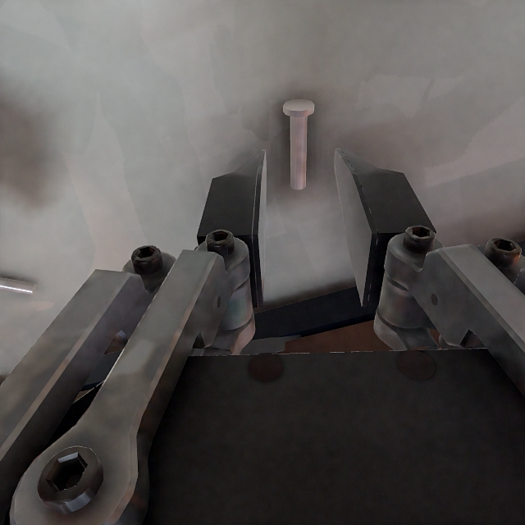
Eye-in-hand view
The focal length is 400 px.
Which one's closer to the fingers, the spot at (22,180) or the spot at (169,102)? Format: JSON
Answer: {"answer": "spot at (169,102)"}
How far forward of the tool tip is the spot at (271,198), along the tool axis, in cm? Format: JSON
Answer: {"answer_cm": 1.1}
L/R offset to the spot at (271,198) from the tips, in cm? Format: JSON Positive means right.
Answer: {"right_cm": -0.9}
